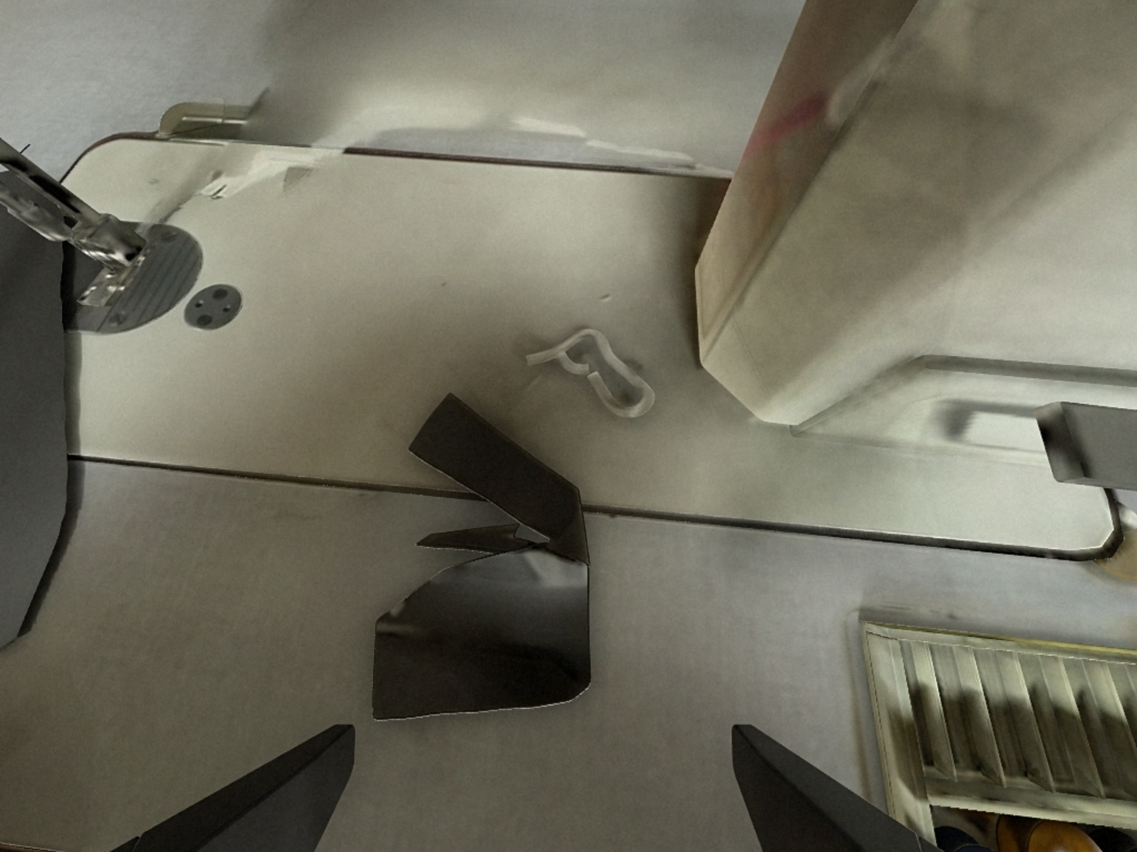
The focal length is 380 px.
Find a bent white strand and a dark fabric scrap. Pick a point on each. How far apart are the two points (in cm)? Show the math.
Bent white strand: at (604, 350), depth ≈ 16.7 cm
Dark fabric scrap: at (442, 657), depth ≈ 12.8 cm
Gap in the image plane ≈ 12.4 cm
Depth gap = 16.7 − 12.8 = 3.9 cm
Straight-line distance = √(gap in the image plane² + depth gap²) = √(12.4² + 3.9²) = 13.0 cm
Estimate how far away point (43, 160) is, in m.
0.22
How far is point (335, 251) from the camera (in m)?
0.19
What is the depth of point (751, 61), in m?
0.25
